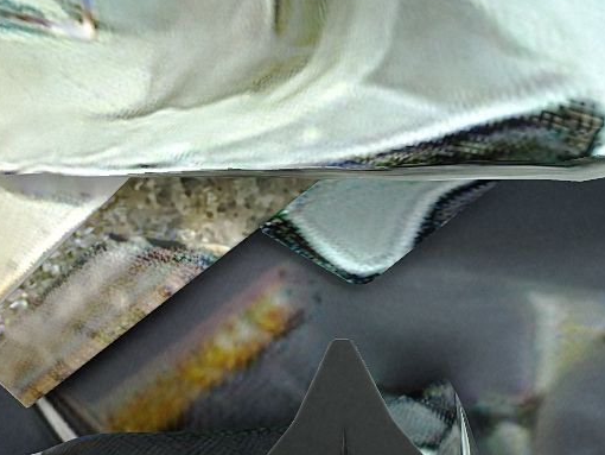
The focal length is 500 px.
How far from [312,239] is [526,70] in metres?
0.08

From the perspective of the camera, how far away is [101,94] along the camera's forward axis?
136 mm

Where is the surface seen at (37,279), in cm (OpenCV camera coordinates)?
(-8.0, 1.6, 15.5)

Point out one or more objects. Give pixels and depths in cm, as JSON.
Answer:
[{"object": "granite stone slab", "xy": [19, 335], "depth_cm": 16.0}]

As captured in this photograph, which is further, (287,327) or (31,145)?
(287,327)

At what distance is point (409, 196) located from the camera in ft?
0.49

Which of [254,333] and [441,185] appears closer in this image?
[441,185]

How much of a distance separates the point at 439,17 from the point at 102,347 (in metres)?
0.14

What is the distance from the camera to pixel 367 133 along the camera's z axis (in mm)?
103

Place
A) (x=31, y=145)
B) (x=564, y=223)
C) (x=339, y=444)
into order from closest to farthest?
1. (x=339, y=444)
2. (x=31, y=145)
3. (x=564, y=223)

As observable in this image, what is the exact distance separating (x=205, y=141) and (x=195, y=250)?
0.04 meters

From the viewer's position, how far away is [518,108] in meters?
0.09

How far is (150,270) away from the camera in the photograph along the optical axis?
15.3 cm

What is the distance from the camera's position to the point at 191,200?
14.7cm

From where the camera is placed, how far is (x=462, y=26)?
0.09m

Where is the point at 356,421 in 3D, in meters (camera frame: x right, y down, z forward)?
(0.008, 0.029, 0.074)

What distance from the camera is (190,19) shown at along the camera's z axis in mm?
131

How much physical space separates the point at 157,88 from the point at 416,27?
0.246 feet
